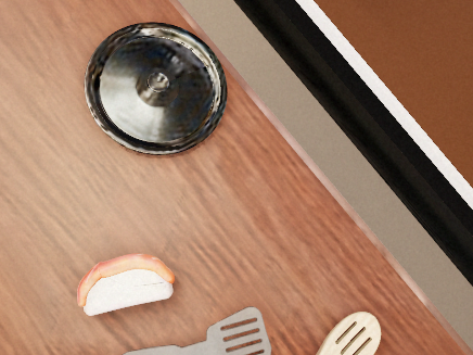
What's the pot lid's width, in mm? Answer in JSON.
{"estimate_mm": 98}
what depth is the pot lid at
Measure in mm. Answer in JSON.
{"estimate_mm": 279}
